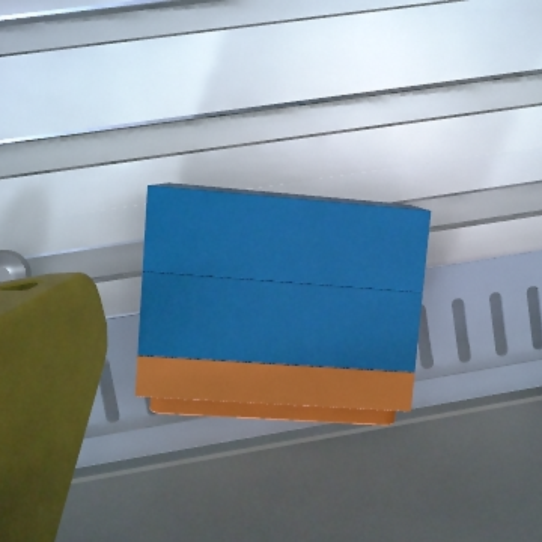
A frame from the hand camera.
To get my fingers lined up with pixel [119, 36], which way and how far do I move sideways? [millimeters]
Left by 72 mm
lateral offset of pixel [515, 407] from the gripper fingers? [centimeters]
Right by 3.7 cm
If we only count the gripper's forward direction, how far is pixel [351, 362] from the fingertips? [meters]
0.045 m
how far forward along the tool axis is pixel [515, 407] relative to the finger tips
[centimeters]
7.1 cm
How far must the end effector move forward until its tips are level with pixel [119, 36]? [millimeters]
113 mm
